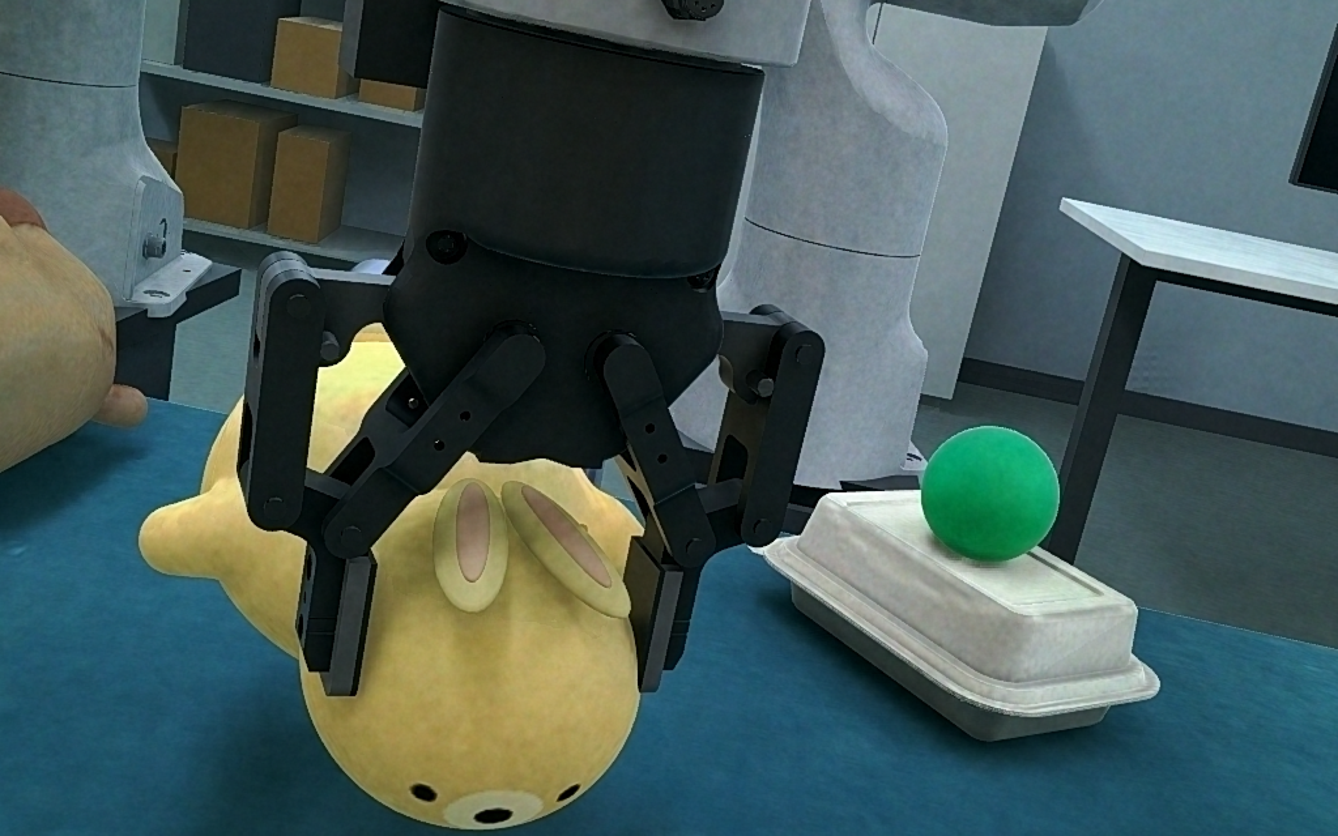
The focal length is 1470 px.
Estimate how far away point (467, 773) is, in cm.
35.5
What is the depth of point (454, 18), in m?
0.313
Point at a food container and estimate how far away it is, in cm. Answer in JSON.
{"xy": [966, 717], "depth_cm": 61.8}
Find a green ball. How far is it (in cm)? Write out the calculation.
Location: (968, 512)
Edges: (921, 493), (1059, 493)
Apparent size = 1059 - 921 = 138 px
True size ≈ 6.1 cm
Distance = focal length × true size / apparent size = 1470 × 6.1 / 138 = 65.0 cm
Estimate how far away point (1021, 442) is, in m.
0.655
